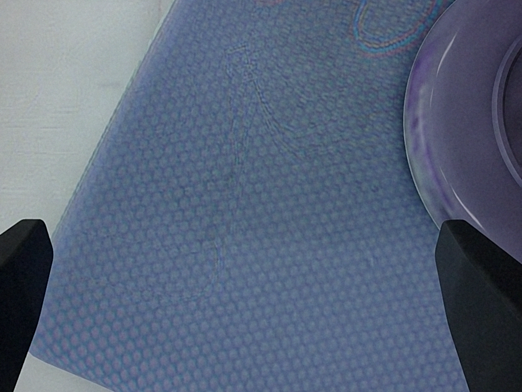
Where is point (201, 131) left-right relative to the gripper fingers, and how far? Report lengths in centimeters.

2.6 centimeters to the left

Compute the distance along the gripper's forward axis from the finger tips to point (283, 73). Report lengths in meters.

0.170 meters

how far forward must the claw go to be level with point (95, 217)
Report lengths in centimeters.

12.0 centimeters

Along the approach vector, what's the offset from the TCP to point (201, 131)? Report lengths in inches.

5.9 inches

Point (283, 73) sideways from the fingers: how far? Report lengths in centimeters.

1.5 centimeters to the right

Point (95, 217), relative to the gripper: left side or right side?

left

